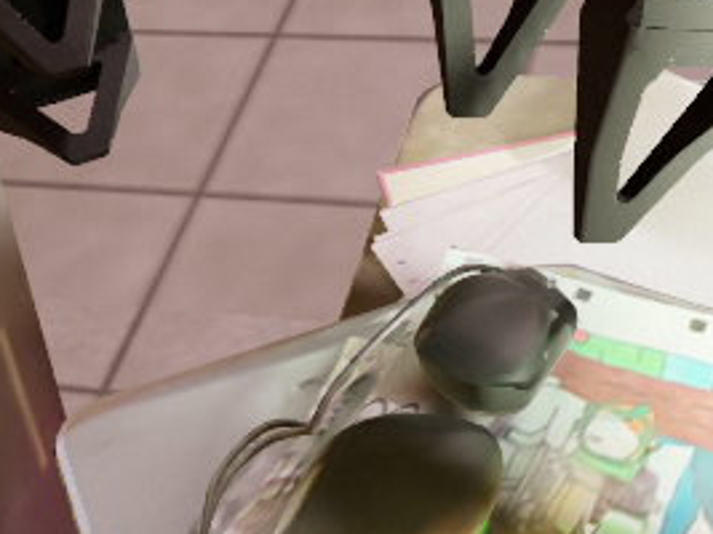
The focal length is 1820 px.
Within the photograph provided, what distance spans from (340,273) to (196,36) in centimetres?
56.5

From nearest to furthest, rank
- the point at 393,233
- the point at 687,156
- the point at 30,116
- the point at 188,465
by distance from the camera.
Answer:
the point at 687,156
the point at 188,465
the point at 30,116
the point at 393,233

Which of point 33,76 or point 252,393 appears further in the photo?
point 33,76

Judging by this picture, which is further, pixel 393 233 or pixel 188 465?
pixel 393 233

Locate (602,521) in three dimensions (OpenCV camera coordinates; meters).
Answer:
(0.068, 0.072, 0.526)

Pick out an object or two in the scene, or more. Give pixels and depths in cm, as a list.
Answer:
- pink edged sheet [495, 161]: 85.5 cm

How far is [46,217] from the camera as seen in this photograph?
2.207m

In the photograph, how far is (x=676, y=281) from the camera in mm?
772

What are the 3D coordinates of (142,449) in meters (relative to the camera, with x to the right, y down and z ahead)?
(-0.069, 0.059, 0.586)

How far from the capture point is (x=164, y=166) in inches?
88.88

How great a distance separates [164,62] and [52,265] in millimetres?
423

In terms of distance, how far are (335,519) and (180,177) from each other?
1.743 meters

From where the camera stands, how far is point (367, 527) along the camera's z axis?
513 millimetres

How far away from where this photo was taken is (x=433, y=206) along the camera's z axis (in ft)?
2.717

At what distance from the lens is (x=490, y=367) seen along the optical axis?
1.796 ft

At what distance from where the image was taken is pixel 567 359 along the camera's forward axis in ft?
1.908

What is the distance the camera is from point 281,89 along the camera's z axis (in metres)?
2.356

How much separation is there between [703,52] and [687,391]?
0.440 ft
